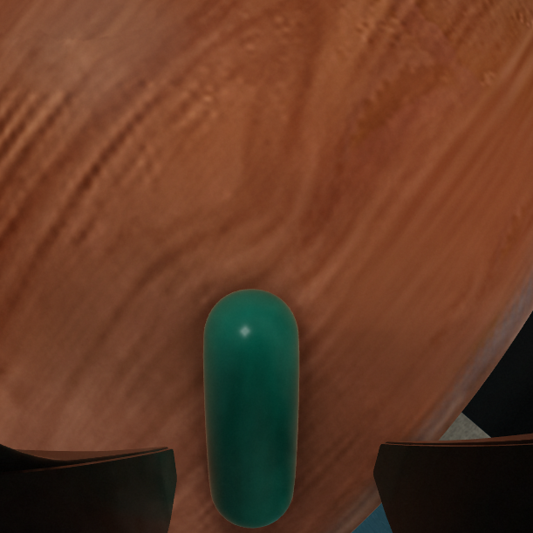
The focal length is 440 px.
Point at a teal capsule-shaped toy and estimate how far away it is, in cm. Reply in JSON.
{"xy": [238, 381], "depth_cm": 10.0}
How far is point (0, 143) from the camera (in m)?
0.118
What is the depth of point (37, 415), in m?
0.125
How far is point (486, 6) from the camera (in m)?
0.121
